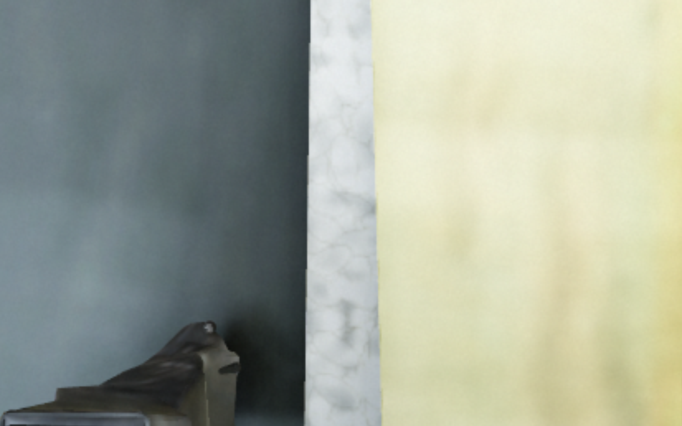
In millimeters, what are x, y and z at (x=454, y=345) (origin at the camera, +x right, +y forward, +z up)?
(9, 128, -11)

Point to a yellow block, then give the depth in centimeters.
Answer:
(486, 316), 12.8 centimeters

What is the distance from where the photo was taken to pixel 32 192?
0.526ft

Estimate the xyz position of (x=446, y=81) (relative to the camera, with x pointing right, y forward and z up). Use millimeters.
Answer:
(8, 123, 10)

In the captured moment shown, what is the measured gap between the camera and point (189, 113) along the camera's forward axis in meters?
0.157

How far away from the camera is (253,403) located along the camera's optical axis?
0.163m

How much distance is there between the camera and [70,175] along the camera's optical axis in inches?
6.28

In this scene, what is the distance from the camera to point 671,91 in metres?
0.122

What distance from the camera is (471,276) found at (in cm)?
12.7

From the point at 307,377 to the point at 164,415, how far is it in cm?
1.9

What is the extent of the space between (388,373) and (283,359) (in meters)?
0.034

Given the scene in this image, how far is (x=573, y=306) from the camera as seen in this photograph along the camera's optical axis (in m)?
0.127

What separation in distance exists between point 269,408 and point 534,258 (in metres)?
0.047

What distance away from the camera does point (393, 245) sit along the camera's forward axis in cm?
12.7
